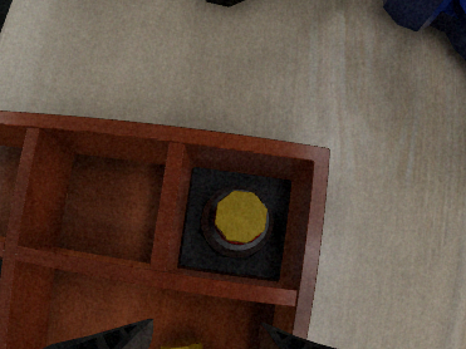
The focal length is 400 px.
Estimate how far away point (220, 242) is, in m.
0.176
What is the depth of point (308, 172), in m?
0.166
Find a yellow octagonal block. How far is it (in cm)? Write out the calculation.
Pixel: (243, 220)
Endpoints: (216, 213), (266, 220)
Apparent span = √((266 − 216)² + (220 − 213)²) = 50 px
Physical span ≈ 2.0 cm
Distance = focal length × physical span / apparent span = 400 × 2.0 / 50 = 16.0 cm
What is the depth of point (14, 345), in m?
0.164
